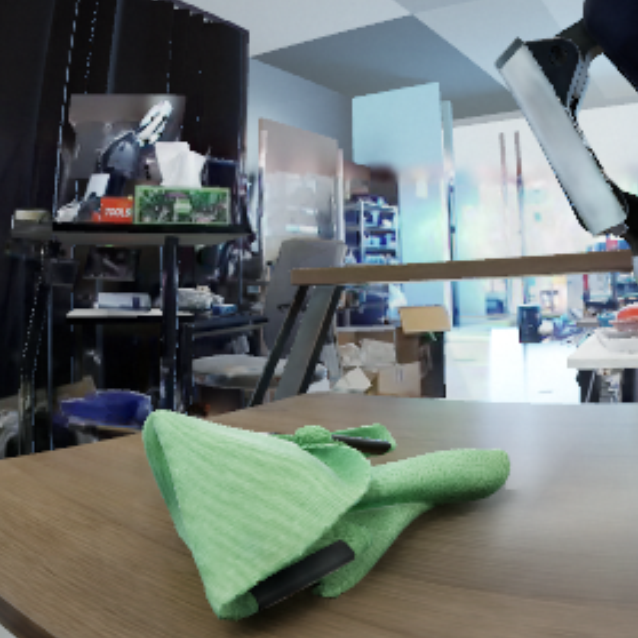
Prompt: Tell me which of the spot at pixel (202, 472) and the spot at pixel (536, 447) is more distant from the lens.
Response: spot at pixel (536, 447)

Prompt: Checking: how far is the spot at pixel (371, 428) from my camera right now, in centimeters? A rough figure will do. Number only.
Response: 37

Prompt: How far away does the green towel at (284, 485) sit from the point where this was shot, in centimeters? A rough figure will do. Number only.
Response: 24

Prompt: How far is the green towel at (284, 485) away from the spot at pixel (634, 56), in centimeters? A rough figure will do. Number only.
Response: 19

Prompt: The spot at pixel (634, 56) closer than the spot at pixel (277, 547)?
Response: Yes

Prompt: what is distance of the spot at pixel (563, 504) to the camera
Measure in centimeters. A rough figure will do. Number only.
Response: 29

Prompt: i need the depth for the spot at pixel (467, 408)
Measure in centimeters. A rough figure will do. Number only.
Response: 54

